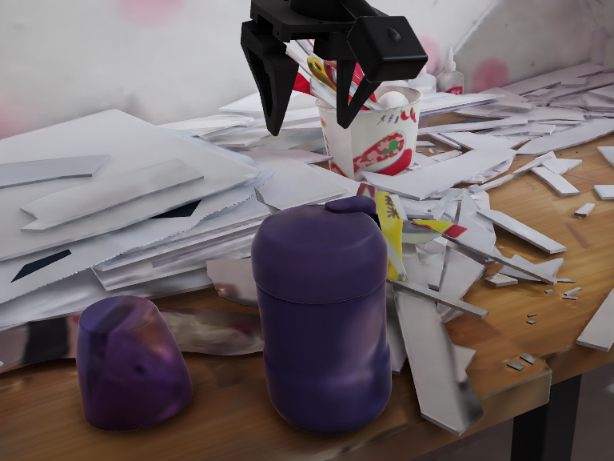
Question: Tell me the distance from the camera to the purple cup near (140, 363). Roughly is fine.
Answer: 15 in.

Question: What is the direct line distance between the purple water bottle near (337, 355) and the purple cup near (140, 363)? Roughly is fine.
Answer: 5 in.

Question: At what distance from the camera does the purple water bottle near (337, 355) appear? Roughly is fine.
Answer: 14 in.

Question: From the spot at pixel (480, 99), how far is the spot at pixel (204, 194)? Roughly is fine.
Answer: 20 in.

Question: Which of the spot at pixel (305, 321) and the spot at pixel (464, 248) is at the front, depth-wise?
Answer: The spot at pixel (305, 321).

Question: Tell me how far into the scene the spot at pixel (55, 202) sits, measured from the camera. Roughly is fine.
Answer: 22 in.

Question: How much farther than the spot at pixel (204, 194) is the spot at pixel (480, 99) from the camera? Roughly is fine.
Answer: 14 in.

